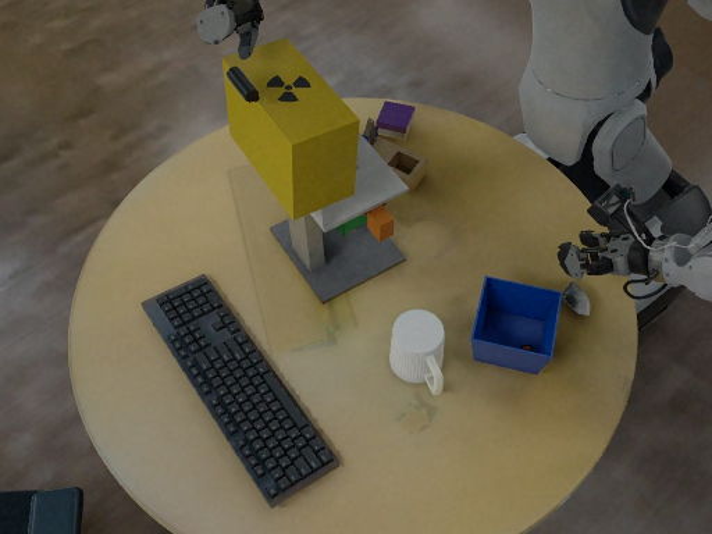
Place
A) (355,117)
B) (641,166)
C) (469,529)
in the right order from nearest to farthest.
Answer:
(355,117)
(469,529)
(641,166)

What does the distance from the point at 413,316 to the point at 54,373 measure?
1.320m

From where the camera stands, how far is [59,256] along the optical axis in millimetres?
2371

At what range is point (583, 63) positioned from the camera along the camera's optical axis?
1357mm

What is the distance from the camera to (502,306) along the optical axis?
52.16 inches

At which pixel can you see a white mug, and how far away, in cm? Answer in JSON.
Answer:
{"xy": [427, 338], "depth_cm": 120.5}

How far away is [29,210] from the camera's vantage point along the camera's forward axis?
8.144 feet

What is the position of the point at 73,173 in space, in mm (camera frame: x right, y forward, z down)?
(-956, 2575, -317)

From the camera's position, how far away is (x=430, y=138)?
1595 mm

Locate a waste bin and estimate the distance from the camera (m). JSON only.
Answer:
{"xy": [516, 319], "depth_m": 1.327}

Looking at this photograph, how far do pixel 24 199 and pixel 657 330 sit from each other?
2020 millimetres

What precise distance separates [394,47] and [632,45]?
1692 mm

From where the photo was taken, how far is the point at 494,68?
9.297 ft

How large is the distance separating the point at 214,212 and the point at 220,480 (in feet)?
1.780

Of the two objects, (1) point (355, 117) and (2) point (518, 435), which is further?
(2) point (518, 435)

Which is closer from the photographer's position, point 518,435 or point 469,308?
point 518,435

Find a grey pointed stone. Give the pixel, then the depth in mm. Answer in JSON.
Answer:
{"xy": [576, 295], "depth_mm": 1323}

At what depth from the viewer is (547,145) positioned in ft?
5.155

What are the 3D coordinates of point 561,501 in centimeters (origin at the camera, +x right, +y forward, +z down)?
(30.9, 114.8, 35.3)

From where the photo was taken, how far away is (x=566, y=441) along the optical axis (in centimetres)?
120.2

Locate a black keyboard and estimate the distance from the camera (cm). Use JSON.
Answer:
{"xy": [209, 362], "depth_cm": 126.8}
